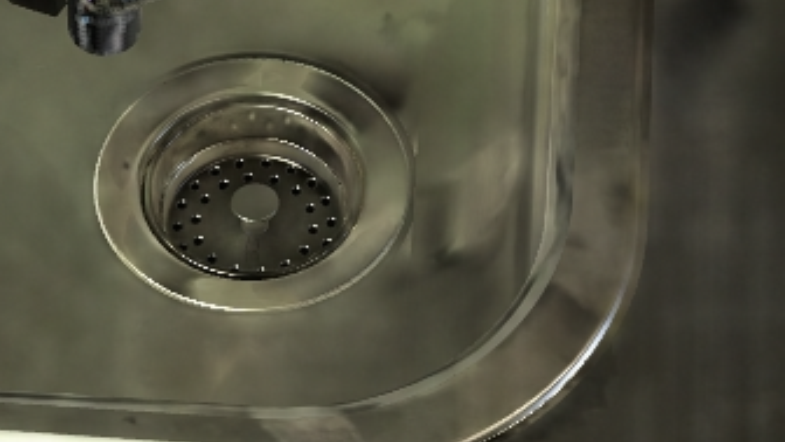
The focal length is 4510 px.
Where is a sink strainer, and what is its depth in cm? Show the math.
Position in the image: (209, 178)
Edge pixels: (143, 191), (362, 191)
Span in the image = 362 − 143 = 219 px
True span ≈ 8.1 cm
Depth = focal length × true span ÷ span in the image = 4510 × 8.1 ÷ 219 = 166.8 cm
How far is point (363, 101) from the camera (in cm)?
169.0
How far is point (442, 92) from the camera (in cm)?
168.5
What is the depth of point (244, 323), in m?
1.629
